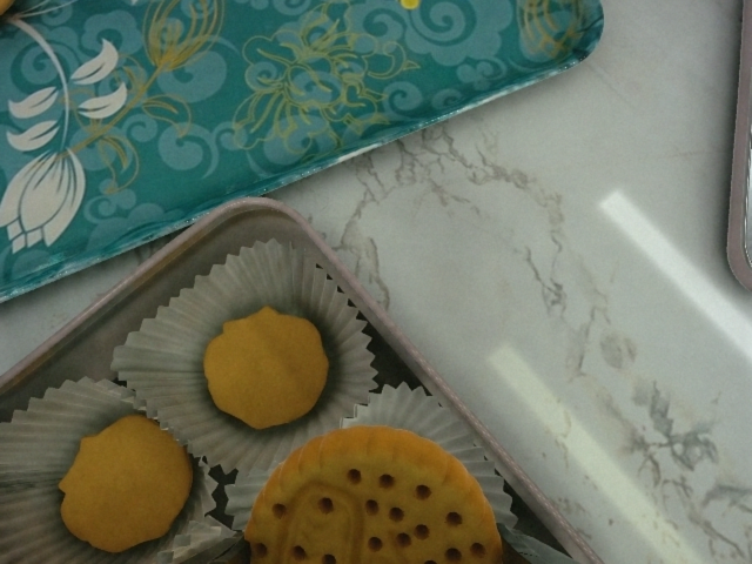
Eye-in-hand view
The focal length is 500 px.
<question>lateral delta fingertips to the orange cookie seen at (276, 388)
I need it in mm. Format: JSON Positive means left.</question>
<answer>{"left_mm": 33}</answer>
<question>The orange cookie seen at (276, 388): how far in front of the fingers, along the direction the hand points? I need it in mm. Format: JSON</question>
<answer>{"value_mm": 68}</answer>
